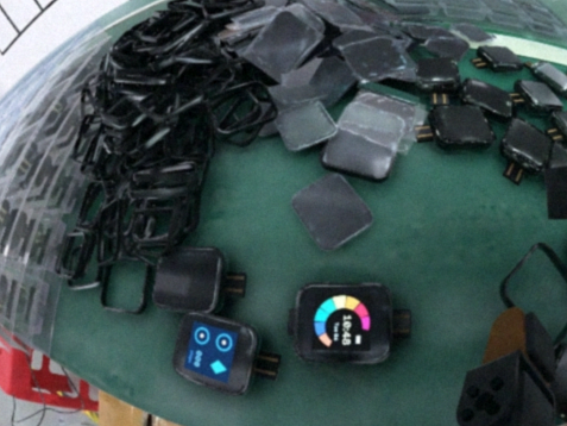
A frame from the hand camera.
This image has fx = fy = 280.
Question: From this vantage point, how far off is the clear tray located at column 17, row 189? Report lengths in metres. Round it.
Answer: 0.15

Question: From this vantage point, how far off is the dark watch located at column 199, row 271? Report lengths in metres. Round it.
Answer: 0.14

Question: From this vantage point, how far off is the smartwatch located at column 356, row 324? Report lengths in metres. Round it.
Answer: 0.11

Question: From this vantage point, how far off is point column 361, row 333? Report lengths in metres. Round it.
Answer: 0.11

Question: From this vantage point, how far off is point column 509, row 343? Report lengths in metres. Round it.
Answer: 0.07

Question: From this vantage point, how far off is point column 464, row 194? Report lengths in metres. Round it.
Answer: 0.14

